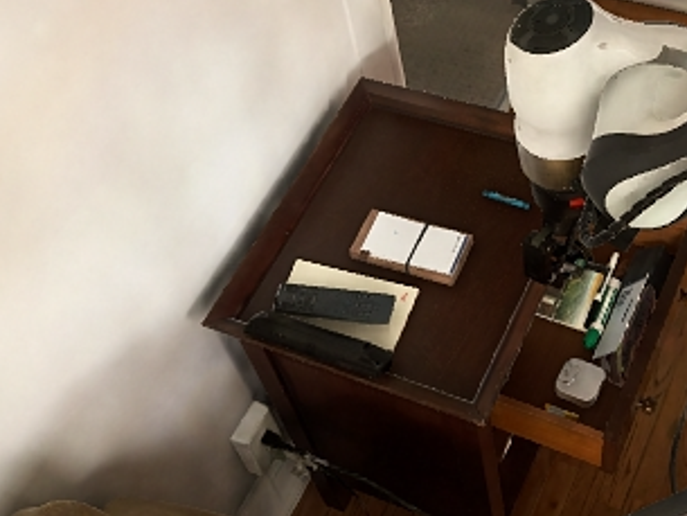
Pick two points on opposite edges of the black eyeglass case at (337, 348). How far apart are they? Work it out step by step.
True span ≈ 20.8 cm
Edges: (250, 319), (391, 366)
Span in pixels = √((391 − 250)² + (366 − 319)²) = 149 px
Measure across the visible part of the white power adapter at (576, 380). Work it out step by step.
True span ≈ 5.9 cm
Edges: (560, 372), (599, 392)
Span in pixels = √((599 − 560)² + (392 − 372)²) = 44 px
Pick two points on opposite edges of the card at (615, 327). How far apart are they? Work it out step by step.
True span ≈ 12.5 cm
Edges: (603, 355), (637, 279)
Span in pixels = √((637 − 603)² + (355 − 279)²) = 83 px
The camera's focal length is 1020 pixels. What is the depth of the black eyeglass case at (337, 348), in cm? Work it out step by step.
Distance from the camera = focal length × true span / span in pixels = 1020 × 20.8 / 149 = 142.4 cm
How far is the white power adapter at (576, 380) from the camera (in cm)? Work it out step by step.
Distance from the camera = focal length × true span / span in pixels = 1020 × 5.9 / 44 = 136.8 cm
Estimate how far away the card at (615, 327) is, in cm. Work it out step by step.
Distance from the camera = focal length × true span / span in pixels = 1020 × 12.5 / 83 = 153.6 cm
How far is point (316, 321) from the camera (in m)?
1.428
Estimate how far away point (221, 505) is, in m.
1.725
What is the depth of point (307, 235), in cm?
152.3
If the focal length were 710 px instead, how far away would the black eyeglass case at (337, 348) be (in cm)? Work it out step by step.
Distance from the camera = focal length × true span / span in pixels = 710 × 20.8 / 149 = 99.1 cm
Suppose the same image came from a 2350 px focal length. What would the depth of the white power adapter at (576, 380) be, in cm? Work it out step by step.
Distance from the camera = focal length × true span / span in pixels = 2350 × 5.9 / 44 = 315.1 cm
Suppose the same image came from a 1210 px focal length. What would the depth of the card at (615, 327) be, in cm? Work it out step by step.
Distance from the camera = focal length × true span / span in pixels = 1210 × 12.5 / 83 = 182.2 cm
